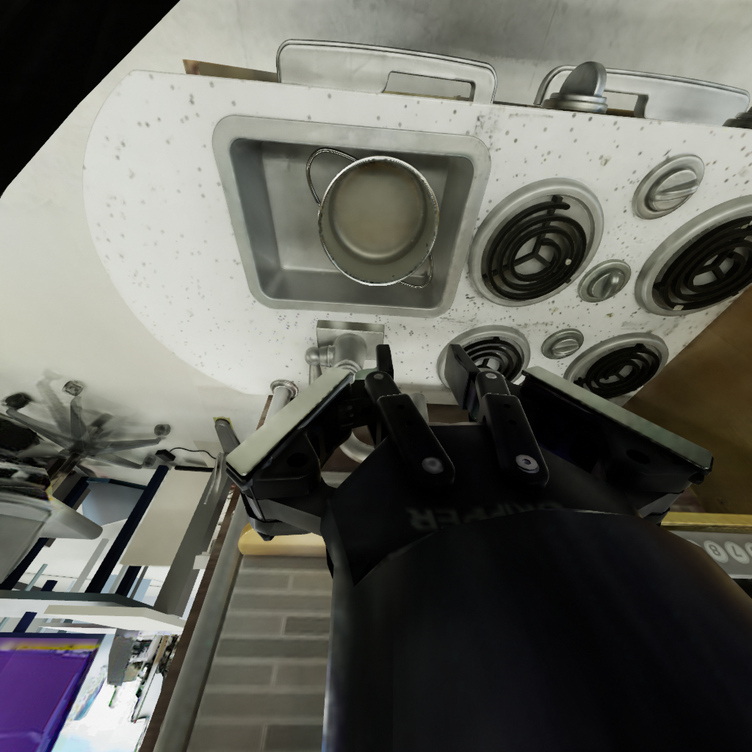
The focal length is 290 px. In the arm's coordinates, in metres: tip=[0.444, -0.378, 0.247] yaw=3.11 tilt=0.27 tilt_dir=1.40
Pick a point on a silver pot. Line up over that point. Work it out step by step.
Silver pot: pixel (384, 221)
Spot straight below the gripper: (398, 218)
Error right in the picture ≈ -0.017 m
Error up in the picture ≈ -0.004 m
Picture right, in the arm's axes = (cos(yaw), sin(yaw)) = (cos(3.11), sin(3.11)) = (-1.000, 0.032)
Picture up, in the arm's axes = (-sin(yaw), cos(yaw)) = (-0.032, -1.000)
Move = error right * picture right + error up * picture up = -0.017 * (-1.000, 0.032) + (-0.004) * (-0.032, -1.000) = (0.017, 0.003) m
New position = tip + move = (0.444, -0.378) + (0.017, 0.003) = (0.461, -0.375) m
Length of the move = sqrt(0.017^2 + 0.003^2) = 0.017 m
Lined up already (within 0.02 m)? 0.017 < 0.02, so yes
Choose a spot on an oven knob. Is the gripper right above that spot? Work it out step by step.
Oven knob: pixel (593, 76)
Spot straight below the gripper: (398, 218)
Error right in the picture ≈ 0.162 m
Error up in the picture ≈ 0.125 m
Picture right, in the arm's axes = (cos(yaw), sin(yaw)) = (cos(3.11), sin(3.11)) = (-1.000, 0.032)
Picture up, in the arm's axes = (-sin(yaw), cos(yaw)) = (-0.032, -1.000)
Move = error right * picture right + error up * picture up = 0.162 * (-1.000, 0.032) + 0.125 * (-0.032, -1.000) = (-0.166, -0.120) m
New position = tip + move = (0.444, -0.378) + (-0.166, -0.120) = (0.278, -0.498) m
Length of the move = sqrt((-0.166)^2 + (-0.120)^2) = 0.205 m
Lined up (within 0.02 m)? 0.205 >= 0.02, so no
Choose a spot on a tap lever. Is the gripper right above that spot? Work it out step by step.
Tap lever: pixel (311, 356)
Spot straight below the gripper: (398, 218)
Error right in the picture ≈ -0.107 m
Error up in the picture ≈ -0.128 m
Picture right, in the arm's axes = (cos(yaw), sin(yaw)) = (cos(3.11), sin(3.11)) = (-1.000, 0.032)
Picture up, in the arm's axes = (-sin(yaw), cos(yaw)) = (-0.032, -1.000)
Move = error right * picture right + error up * picture up = -0.107 * (-1.000, 0.032) + (-0.128) * (-0.032, -1.000) = (0.111, 0.125) m
New position = tip + move = (0.444, -0.378) + (0.111, 0.125) = (0.555, -0.253) m
Length of the move = sqrt(0.111^2 + 0.125^2) = 0.167 m
Lined up (within 0.02 m)? 0.167 >= 0.02, so no
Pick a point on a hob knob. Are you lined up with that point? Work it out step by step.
Hob knob: pixel (684, 178)
Spot straight below the gripper: (398, 218)
Error right in the picture ≈ 0.252 m
Error up in the picture ≈ 0.061 m
Picture right, in the arm's axes = (cos(yaw), sin(yaw)) = (cos(3.11), sin(3.11)) = (-1.000, 0.032)
Picture up, in the arm's axes = (-sin(yaw), cos(yaw)) = (-0.032, -1.000)
Move = error right * picture right + error up * picture up = 0.252 * (-1.000, 0.032) + 0.061 * (-0.032, -1.000) = (-0.254, -0.053) m
New position = tip + move = (0.444, -0.378) + (-0.254, -0.053) = (0.190, -0.431) m
Length of the move = sqrt((-0.254)^2 + (-0.053)^2) = 0.259 m
Lined up (within 0.02 m)? 0.259 >= 0.02, so no
